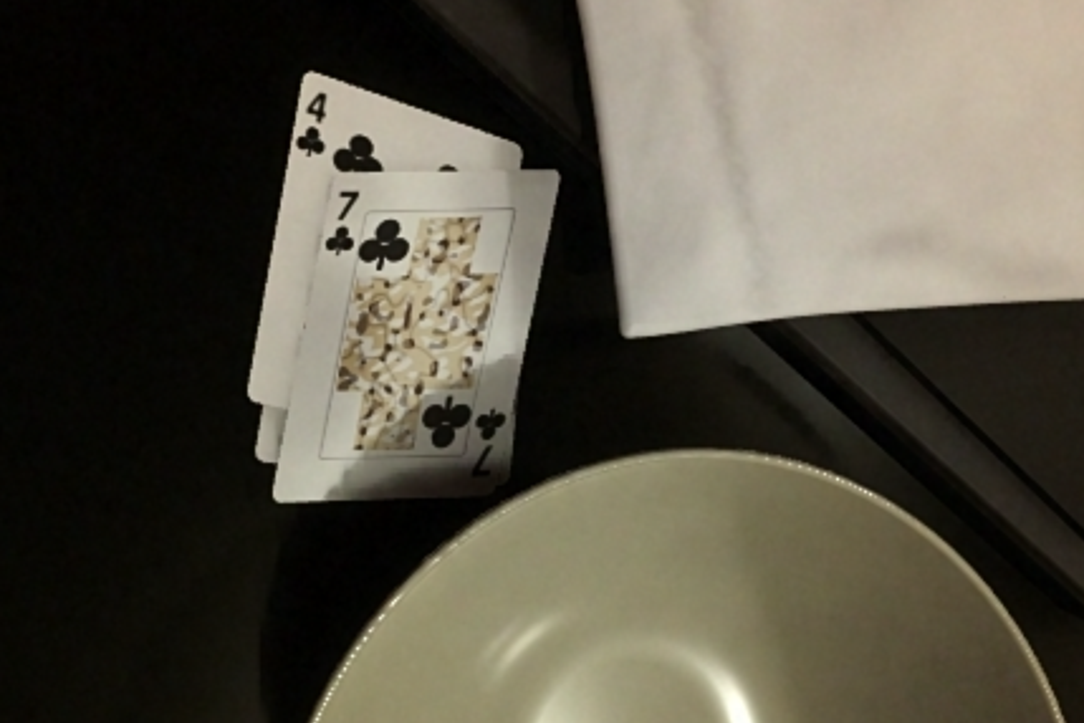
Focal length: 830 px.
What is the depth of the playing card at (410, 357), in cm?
21.1
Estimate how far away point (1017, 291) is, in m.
0.201
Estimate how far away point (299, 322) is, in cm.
21.0
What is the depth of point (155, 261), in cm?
21.7
